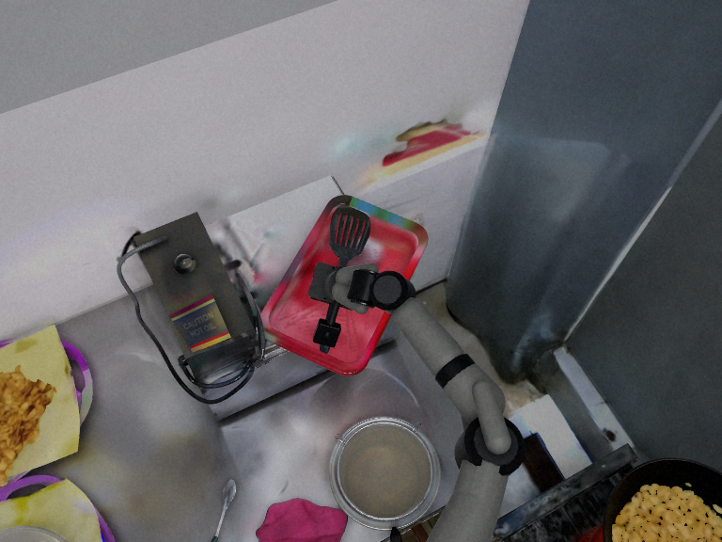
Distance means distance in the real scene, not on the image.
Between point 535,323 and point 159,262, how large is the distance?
142.3 centimetres

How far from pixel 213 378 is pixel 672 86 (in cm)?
108.6

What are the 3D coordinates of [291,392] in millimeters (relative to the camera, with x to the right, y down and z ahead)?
(-160, 281, 1564)

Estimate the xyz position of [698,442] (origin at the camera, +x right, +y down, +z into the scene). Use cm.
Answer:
(93.4, 47.4, 187.1)

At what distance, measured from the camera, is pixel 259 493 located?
4.779 ft

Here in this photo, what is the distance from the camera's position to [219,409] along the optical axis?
1.468 metres

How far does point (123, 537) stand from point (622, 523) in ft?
3.371

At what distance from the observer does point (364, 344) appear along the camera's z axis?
53.20 inches

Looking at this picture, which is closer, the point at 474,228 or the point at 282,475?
the point at 282,475

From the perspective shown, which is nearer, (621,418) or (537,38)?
(537,38)

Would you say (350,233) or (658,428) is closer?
(350,233)

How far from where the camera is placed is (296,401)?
1.555m

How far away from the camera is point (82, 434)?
150.6cm

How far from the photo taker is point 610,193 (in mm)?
1690

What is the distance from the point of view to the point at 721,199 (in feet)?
4.788

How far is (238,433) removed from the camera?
1.517m

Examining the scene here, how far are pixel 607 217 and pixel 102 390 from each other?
1321 millimetres
